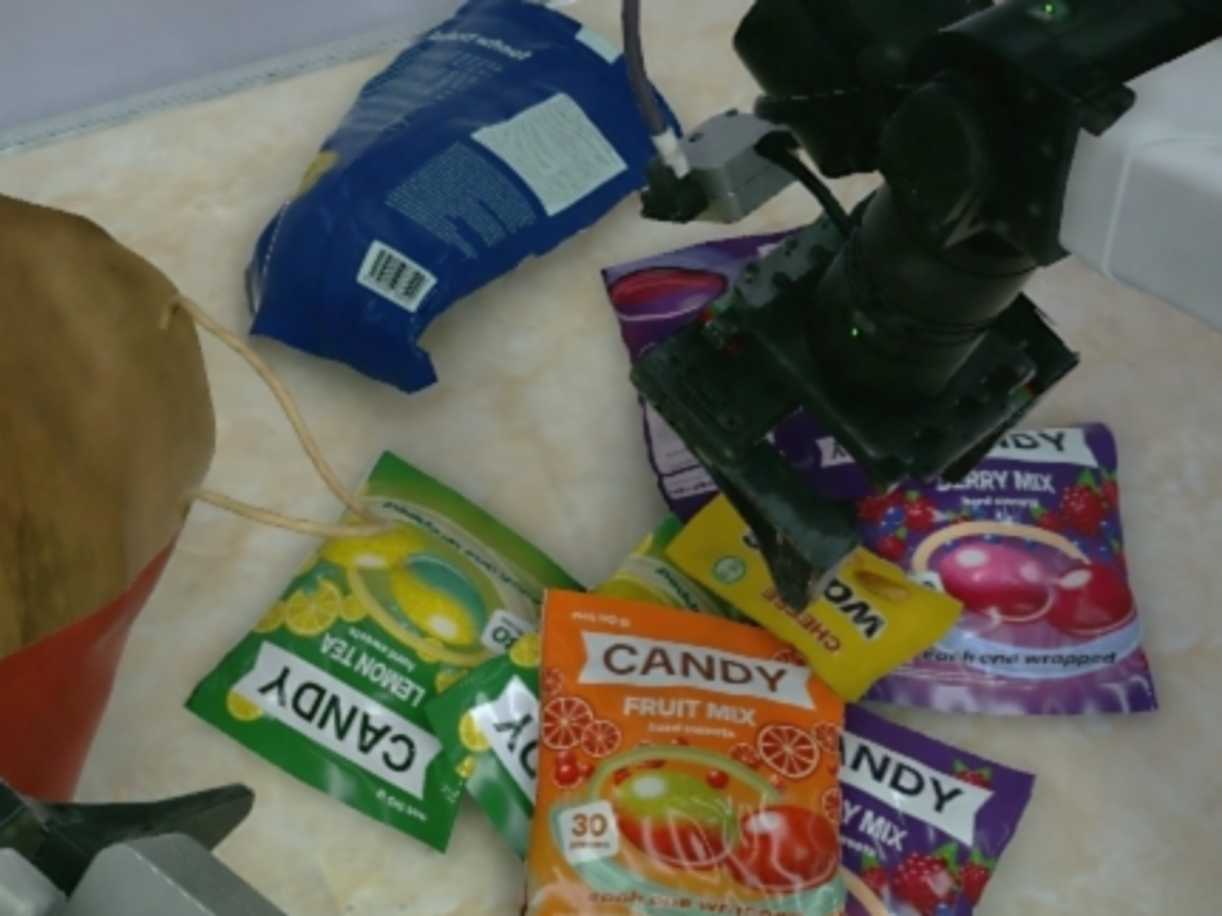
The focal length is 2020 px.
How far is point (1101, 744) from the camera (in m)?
0.87
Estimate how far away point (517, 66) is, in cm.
101.5
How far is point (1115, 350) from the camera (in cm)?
97.9
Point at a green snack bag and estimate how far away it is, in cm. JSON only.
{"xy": [491, 713], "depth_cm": 83.8}
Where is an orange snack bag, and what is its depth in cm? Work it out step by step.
Position in the image: (662, 718)
Edge pixels: (536, 774), (841, 797)
Span in the image = √((841 - 536)² + (797 - 774)²) = 306 px
Physical span ≈ 12.2 cm
Distance = focal length · physical span / span in the image = 2020 · 12.2 / 306 = 80.5 cm
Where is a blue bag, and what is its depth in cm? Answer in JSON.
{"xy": [418, 174], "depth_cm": 93.2}
